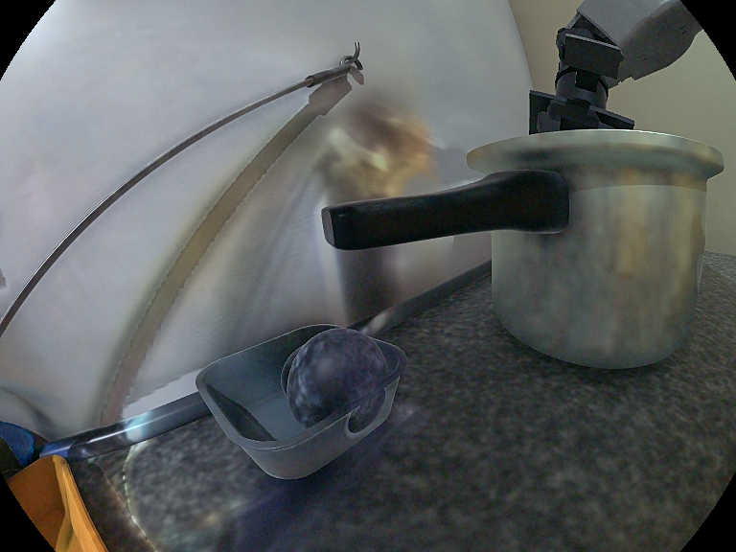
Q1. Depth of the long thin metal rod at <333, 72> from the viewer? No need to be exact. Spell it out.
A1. twenty centimetres

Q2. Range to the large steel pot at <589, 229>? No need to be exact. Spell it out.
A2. thirteen centimetres

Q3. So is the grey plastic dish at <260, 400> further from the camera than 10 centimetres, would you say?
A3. yes

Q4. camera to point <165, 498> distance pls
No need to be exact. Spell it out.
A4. nine centimetres

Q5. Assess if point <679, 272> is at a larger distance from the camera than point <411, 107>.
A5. no

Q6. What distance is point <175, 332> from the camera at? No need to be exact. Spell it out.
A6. sixteen centimetres

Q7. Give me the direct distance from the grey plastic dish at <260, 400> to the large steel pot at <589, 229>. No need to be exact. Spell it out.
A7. twenty-four centimetres

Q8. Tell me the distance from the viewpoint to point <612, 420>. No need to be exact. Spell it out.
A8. eleven centimetres

